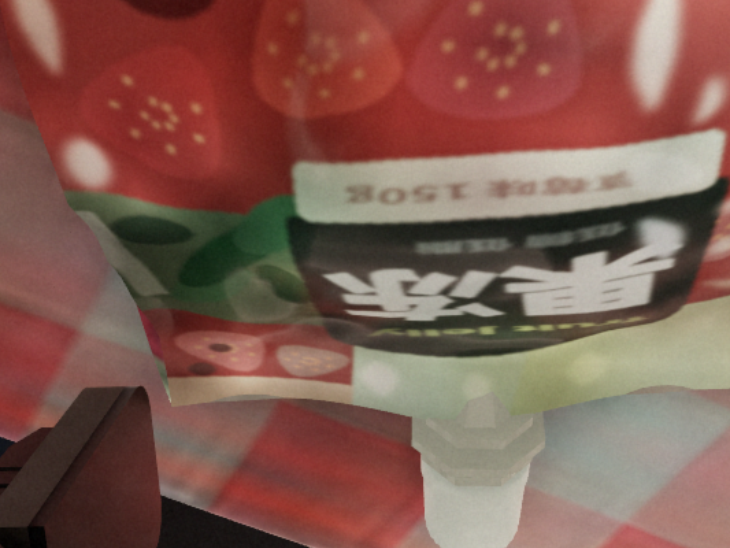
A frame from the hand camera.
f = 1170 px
the point at (125, 374)/the point at (655, 332) closer to camera ... the point at (655, 332)
camera range to the point at (689, 293) ... 13.0 cm
real distance the point at (655, 332) to the point at (114, 219) ... 6.6 cm
point-to-point distance the point at (100, 350)–the point at (125, 374) ... 0.6 cm
distance between the point at (703, 347) and the point at (689, 293) ... 1.8 cm
nearest to cam (the point at (100, 350)|the point at (703, 347)) ... the point at (703, 347)
